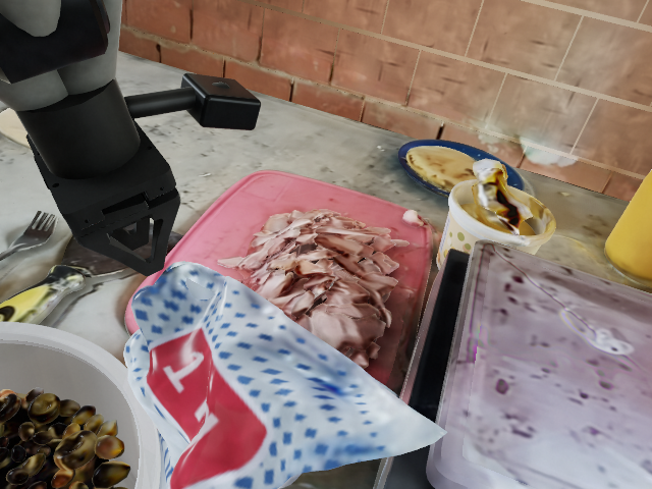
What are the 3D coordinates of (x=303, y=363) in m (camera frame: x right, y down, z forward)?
(-0.009, 0.048, 0.203)

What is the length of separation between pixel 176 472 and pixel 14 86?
0.198 metres

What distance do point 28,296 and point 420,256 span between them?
38.8 cm

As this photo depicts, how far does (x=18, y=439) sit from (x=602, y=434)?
1.105 feet

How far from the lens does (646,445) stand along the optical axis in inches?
11.26

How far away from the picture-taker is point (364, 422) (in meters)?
0.181

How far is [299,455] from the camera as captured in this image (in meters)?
0.172

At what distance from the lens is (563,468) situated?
265 mm

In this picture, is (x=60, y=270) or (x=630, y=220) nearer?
(x=60, y=270)

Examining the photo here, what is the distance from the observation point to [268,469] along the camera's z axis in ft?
0.586

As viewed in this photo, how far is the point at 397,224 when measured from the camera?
0.622 m

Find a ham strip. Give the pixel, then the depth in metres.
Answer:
[349,308], 0.457 metres

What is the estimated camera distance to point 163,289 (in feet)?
0.762

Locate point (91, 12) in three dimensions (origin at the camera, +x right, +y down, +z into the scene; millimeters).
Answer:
(-102, -101, 220)

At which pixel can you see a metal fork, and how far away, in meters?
(42,236), 0.501 meters

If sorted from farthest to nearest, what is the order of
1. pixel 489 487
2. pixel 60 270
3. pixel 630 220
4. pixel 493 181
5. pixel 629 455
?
pixel 630 220 → pixel 493 181 → pixel 60 270 → pixel 629 455 → pixel 489 487

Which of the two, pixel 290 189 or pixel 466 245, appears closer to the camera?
pixel 466 245

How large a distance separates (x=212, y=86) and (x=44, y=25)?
130 millimetres

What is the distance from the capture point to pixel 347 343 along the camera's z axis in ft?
1.403
